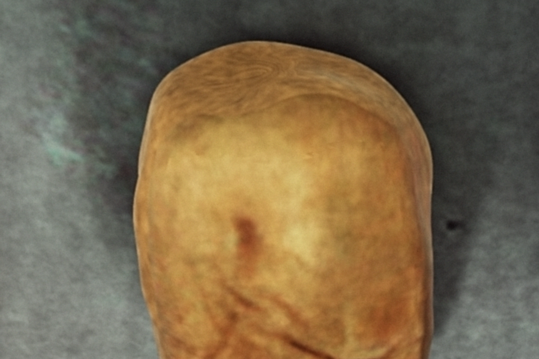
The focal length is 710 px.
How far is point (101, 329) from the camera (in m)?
0.167
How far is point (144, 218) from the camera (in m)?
0.100
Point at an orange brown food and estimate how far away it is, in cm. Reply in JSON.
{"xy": [275, 279], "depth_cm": 10.0}
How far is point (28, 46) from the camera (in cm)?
13.1
